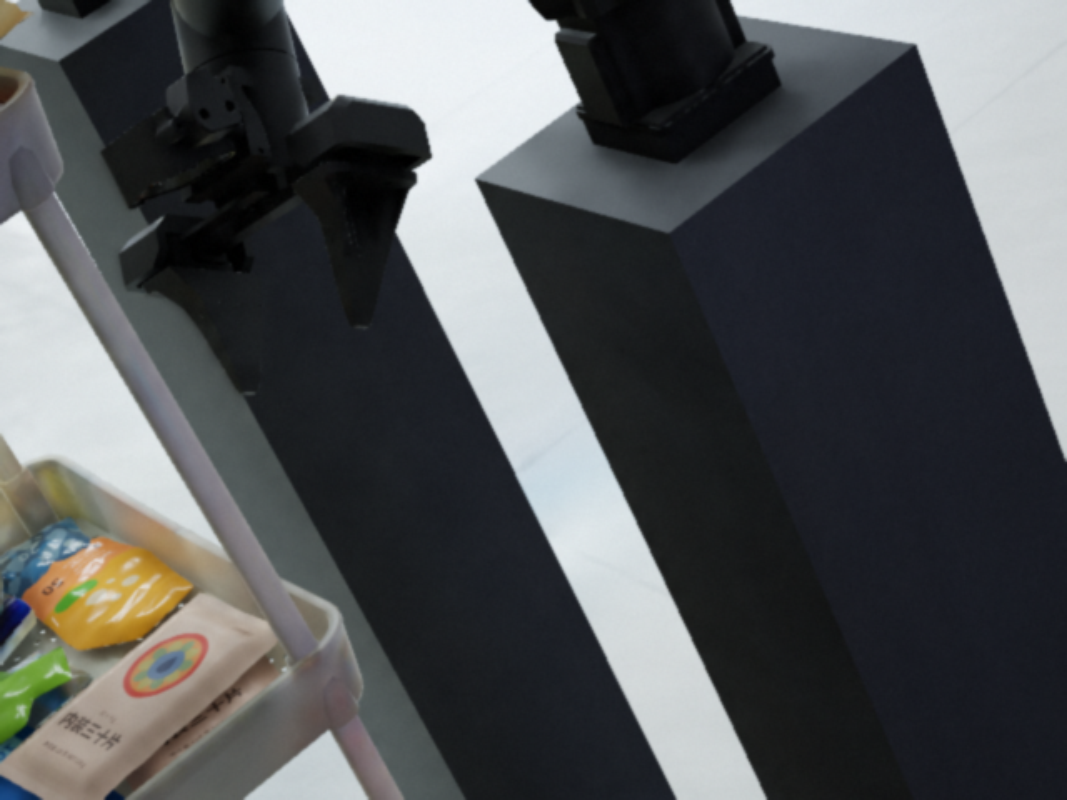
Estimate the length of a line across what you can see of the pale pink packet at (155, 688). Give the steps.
True span ≈ 13.6 cm
Edge pixels: (35, 794), (243, 612)
Apparent span = √((243 − 35)² + (794 − 612)²) = 276 px
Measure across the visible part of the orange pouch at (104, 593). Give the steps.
True span ≈ 7.0 cm
Edge pixels: (61, 638), (148, 550)
Apparent span = √((148 − 61)² + (638 − 550)²) = 124 px
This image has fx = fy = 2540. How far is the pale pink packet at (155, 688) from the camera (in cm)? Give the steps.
Distance from the camera = focal length × true span ÷ apparent span = 2540 × 13.6 ÷ 276 = 125.2 cm
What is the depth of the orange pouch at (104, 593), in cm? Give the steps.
Distance from the camera = focal length × true span ÷ apparent span = 2540 × 7.0 ÷ 124 = 143.4 cm
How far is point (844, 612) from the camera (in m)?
1.083
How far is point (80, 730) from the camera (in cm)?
122.6
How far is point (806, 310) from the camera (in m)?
1.033
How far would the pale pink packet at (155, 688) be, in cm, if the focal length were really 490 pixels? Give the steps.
Distance from the camera = focal length × true span ÷ apparent span = 490 × 13.6 ÷ 276 = 24.1 cm
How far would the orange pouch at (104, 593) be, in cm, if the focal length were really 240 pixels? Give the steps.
Distance from the camera = focal length × true span ÷ apparent span = 240 × 7.0 ÷ 124 = 13.5 cm
